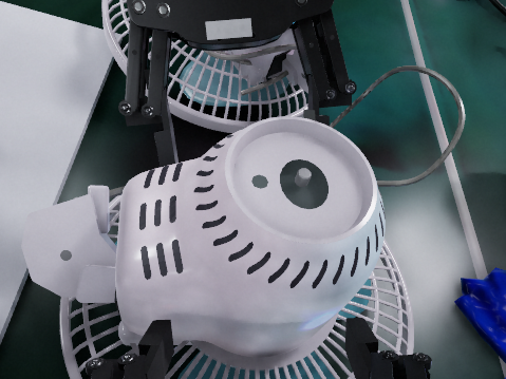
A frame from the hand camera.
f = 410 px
**How far from the tips of my gripper is the point at [319, 59]? Tell me briefly.**
The point at [319, 59] sits 132 mm from the gripper's fingertips.

**Right or left: which way to slide the gripper toward the point at [102, 227]? Use a full sentence.**
Relative to the end effector, the point at [102, 227] falls on the left.

**Along the gripper's own up/down axis, how far is the point at [102, 227] from the gripper's pointing line? Use a full sentence.**
The up/down offset of the point at [102, 227] from the tool axis, in the tool frame, is 35 mm up.

**What's the remaining forward stroke to the point at [102, 227]? Use a full sentence.**
The along-axis distance from the fingertips to the point at [102, 227] works out to 42 mm.

